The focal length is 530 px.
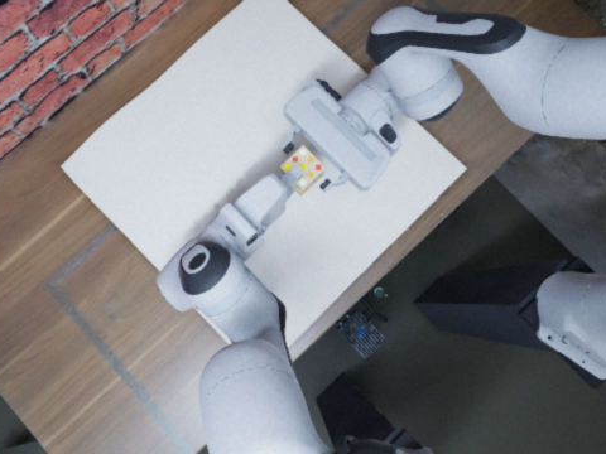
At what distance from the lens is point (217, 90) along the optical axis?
3.764 ft

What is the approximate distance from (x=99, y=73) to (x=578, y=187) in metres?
1.440

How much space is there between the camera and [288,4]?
1.182 metres

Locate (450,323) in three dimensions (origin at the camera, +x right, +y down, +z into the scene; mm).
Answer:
(475, 314, 1759)

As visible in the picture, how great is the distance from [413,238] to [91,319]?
0.696m

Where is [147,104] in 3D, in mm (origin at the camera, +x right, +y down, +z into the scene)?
(-340, -268, 1135)

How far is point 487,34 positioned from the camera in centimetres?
64.8

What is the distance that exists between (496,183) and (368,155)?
1.330 metres

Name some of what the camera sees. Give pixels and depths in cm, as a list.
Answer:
- cube [311,178]: 86.5 cm

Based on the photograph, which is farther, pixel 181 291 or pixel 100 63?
pixel 100 63

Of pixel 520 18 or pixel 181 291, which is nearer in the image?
pixel 181 291

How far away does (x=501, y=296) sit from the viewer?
1.255 meters

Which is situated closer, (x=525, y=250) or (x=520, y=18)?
(x=520, y=18)

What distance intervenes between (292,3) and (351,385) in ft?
3.677

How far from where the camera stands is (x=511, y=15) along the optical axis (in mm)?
1214

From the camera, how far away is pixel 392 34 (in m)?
0.760

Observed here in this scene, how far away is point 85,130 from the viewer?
113.4 centimetres

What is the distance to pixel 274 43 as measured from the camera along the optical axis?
116.8 cm
